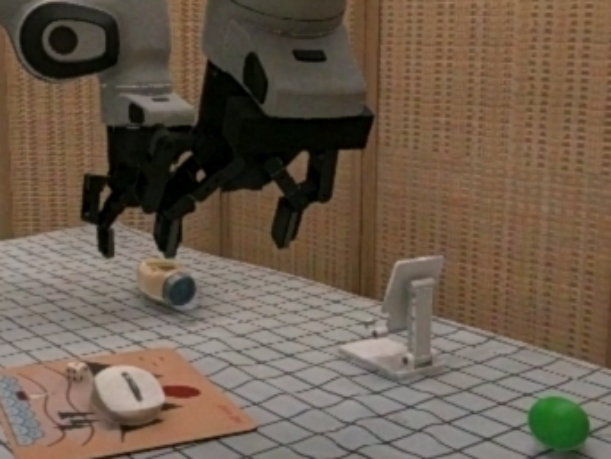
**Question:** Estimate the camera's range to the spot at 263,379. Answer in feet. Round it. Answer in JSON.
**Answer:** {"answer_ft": 3}

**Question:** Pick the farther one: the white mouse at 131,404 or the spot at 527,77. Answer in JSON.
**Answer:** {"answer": "spot at 527,77"}

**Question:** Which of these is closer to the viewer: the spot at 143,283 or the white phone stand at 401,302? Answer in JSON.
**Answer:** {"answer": "white phone stand at 401,302"}

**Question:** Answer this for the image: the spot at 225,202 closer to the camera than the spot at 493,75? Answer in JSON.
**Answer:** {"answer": false}

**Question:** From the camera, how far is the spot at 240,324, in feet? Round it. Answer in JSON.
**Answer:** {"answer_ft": 4}

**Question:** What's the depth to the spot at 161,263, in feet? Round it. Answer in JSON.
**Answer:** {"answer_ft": 4}

